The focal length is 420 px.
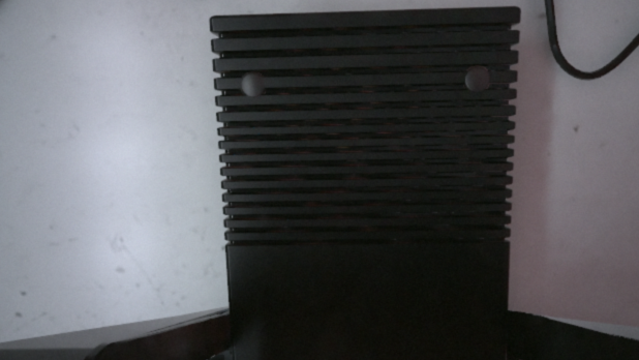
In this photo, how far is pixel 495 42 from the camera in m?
0.09

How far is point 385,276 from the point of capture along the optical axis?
0.320 ft

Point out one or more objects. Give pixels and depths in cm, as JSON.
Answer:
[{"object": "black ribbed box", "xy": [365, 282], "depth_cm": 9.8}]

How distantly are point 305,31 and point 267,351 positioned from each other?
0.07 m

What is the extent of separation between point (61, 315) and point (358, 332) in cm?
10.6

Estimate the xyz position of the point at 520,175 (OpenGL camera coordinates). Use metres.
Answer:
(0.064, 0.001, -0.130)

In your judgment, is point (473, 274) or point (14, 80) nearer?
point (473, 274)

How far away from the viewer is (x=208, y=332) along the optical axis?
0.09 metres

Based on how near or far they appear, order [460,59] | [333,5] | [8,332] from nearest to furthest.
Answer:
1. [460,59]
2. [333,5]
3. [8,332]

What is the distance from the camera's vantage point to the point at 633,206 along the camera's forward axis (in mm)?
129

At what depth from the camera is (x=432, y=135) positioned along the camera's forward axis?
3.65 inches

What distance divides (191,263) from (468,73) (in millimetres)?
103

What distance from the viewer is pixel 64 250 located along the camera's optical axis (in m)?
0.14

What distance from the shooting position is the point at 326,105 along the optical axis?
9.4cm

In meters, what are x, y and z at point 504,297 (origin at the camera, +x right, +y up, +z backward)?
(0.043, -0.027, -0.096)

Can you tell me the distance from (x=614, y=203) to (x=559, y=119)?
3.2 centimetres

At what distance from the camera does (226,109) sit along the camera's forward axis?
96 mm
